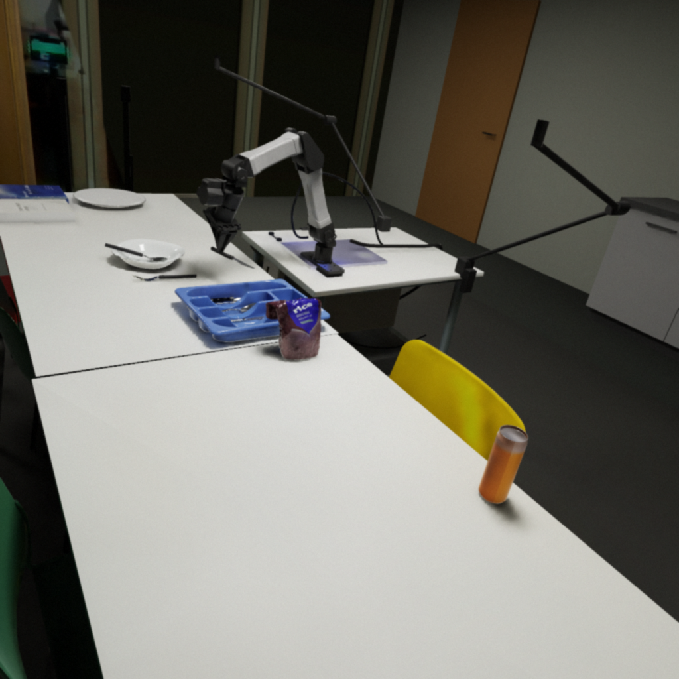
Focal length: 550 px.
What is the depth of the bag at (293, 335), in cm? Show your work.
Actual span ≈ 14.9 cm
Edge pixels: (293, 299), (293, 360)
Span in pixels = 360 − 299 = 61 px
Depth = focal length × actual span ÷ span in pixels = 550 × 14.9 ÷ 61 = 134.3 cm
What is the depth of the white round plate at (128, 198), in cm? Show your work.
Actual span ≈ 28.3 cm
Edge pixels: (74, 197), (145, 197)
Span in pixels = 145 − 74 = 71 px
Depth = focal length × actual span ÷ span in pixels = 550 × 28.3 ÷ 71 = 219.2 cm
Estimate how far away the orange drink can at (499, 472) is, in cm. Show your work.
Actual span ≈ 14.6 cm
Edge pixels: (489, 501), (516, 426)
Span in pixels = √((516 − 489)² + (501 − 426)²) = 80 px
Depth = focal length × actual span ÷ span in pixels = 550 × 14.6 ÷ 80 = 100.4 cm
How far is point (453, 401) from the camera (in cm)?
139.4
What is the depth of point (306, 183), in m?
1.731
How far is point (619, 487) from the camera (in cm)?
230.6
